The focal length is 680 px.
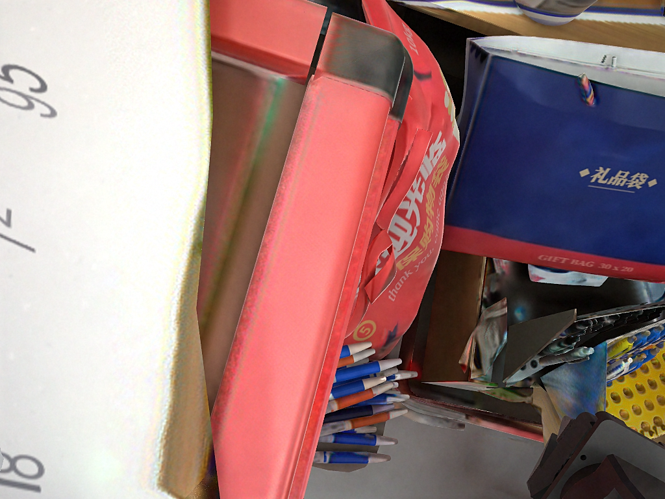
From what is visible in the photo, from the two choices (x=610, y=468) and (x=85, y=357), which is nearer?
(x=85, y=357)

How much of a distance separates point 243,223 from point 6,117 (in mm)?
120

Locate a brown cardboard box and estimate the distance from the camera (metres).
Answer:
[455, 366], 0.777 metres

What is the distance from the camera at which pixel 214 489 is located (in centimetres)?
29.0

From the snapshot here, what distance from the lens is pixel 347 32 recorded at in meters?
0.365

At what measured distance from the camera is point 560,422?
2.423 ft

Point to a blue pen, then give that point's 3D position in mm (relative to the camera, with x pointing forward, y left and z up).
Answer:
[362, 368], at (585, -26, -103)

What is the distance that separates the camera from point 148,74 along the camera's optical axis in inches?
12.44

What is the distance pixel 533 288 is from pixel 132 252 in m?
0.588

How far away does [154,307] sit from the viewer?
0.300 metres

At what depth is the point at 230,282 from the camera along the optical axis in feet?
1.121

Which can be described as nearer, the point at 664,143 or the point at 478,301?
the point at 664,143

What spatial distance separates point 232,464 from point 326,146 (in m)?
0.164

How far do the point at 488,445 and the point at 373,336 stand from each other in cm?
64.5

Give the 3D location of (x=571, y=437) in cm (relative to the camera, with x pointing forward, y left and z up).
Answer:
(45.5, -16.1, -12.7)

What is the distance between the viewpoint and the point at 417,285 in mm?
600

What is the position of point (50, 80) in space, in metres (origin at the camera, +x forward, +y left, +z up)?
(0.311, 0.130, 0.078)

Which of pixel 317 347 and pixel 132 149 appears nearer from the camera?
pixel 132 149

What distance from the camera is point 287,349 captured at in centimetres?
32.9
